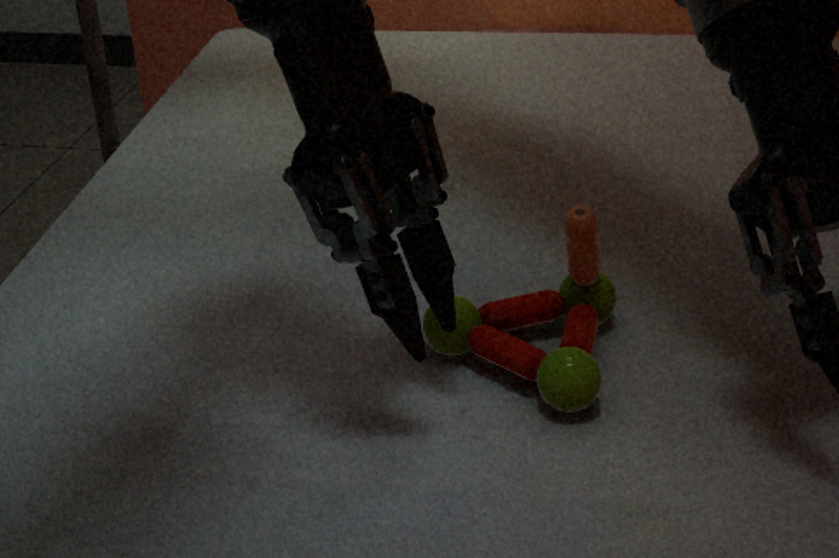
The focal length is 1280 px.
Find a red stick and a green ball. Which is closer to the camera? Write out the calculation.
Red stick: at (534, 304), depth ≈ 74.0 cm
Green ball: at (572, 368), depth ≈ 66.8 cm
Comparison: 66.8 < 74.0
Closer to the camera: green ball
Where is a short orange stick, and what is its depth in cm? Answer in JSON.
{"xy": [581, 272], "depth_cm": 73.0}
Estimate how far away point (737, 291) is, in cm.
78.8
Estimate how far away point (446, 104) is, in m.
1.066
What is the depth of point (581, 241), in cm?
71.4
